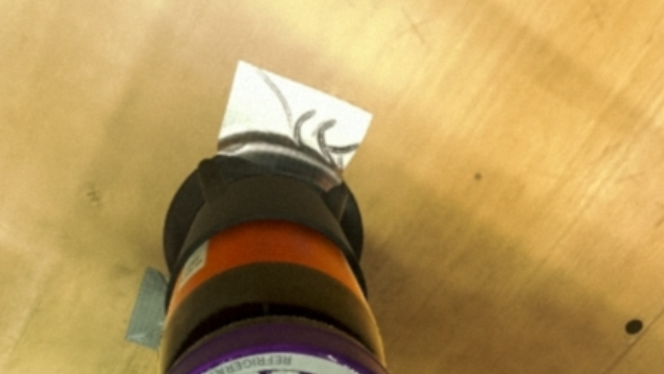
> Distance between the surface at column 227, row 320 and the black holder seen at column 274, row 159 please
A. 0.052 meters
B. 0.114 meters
B
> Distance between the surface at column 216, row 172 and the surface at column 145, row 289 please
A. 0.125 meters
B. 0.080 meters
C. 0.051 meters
B
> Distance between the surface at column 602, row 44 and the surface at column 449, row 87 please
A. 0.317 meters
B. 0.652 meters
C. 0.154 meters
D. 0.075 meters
D
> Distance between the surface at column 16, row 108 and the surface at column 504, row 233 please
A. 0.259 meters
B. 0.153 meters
A
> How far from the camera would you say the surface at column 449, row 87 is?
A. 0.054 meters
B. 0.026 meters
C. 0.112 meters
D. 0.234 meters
D
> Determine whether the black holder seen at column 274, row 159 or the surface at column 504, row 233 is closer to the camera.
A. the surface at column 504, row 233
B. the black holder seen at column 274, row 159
B
